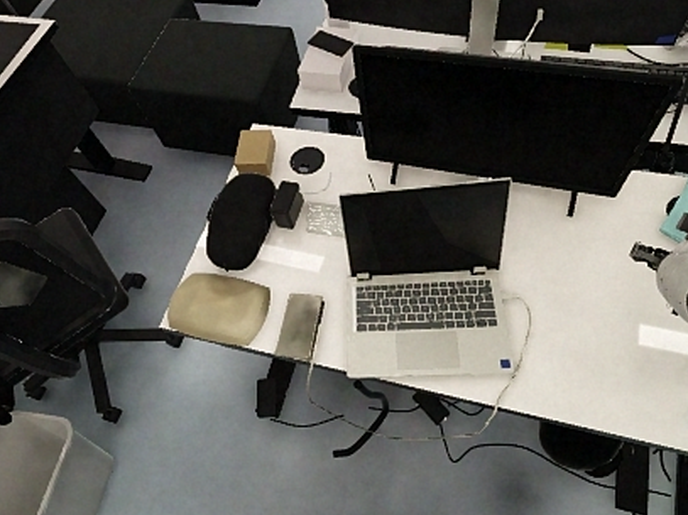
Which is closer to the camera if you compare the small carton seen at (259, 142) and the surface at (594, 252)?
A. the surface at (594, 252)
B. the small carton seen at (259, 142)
A
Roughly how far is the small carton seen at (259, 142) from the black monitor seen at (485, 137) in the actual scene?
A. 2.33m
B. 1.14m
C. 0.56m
C
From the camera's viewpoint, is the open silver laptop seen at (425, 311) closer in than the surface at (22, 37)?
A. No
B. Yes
B
